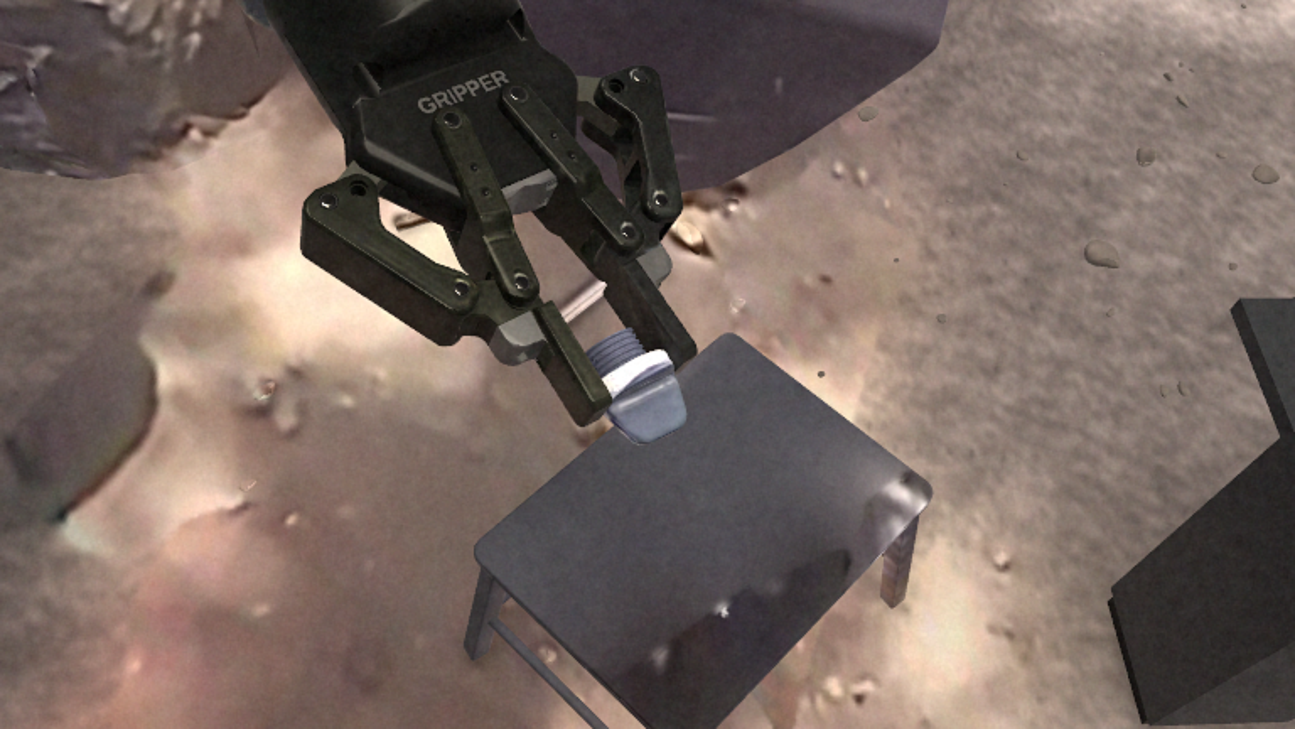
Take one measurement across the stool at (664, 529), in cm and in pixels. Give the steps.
Actual size ~ 19.0 cm
Opposite edges: (592, 443), (777, 663)
Apparent size = sqrt((777 - 592)**2 + (663 - 443)**2) = 287 px
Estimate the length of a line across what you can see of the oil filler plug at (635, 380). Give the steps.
Actual size ~ 3.7 cm
Opposite edges: (621, 330), (654, 441)
Apparent size = sqrt((654 - 621)**2 + (441 - 330)**2) = 116 px
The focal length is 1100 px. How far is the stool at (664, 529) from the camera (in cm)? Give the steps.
Distance = focal length * actual size / apparent size = 1100 * 19.0 / 287 = 72.8 cm
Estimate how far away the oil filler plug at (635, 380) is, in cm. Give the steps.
Distance = focal length * actual size / apparent size = 1100 * 3.7 / 116 = 35.1 cm
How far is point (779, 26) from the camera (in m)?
0.886
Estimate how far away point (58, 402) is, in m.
0.966
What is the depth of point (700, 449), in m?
0.757
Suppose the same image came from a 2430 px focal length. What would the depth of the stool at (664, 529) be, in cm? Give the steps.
Distance = focal length * actual size / apparent size = 2430 * 19.0 / 287 = 160.9 cm
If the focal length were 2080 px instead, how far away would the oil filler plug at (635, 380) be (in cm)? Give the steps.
Distance = focal length * actual size / apparent size = 2080 * 3.7 / 116 = 66.3 cm
